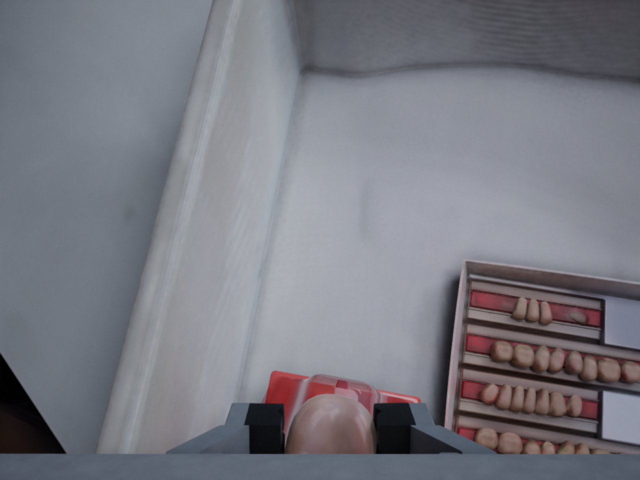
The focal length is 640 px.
Camera-to-spot at 260,399 range? Measure in centimeters. Answer in a sentence. -> The camera is 29 cm from the spot at 260,399.
quick q: the spot at 437,436 under 38 cm from the cam? -> yes
camera distance: the spot at 149,266 less than the spot at 504,227? -> yes
Of the spot at 229,16 and the spot at 503,400, which has the smaller depth? Answer in a sentence. -> That would be the spot at 229,16.
Need depth of the spot at 278,369 from the camera. Measure in centimeters. Tell me briefly. -> Around 29 cm.
How far are the spot at 503,400 and the spot at 278,369 from each other? Measure in centimeters. Answer in a sentence. -> It comes to 10 cm.
How far is the spot at 504,227 to the spot at 229,16? Measure in centimeters. Tell me briefly. -> Roughly 17 cm.
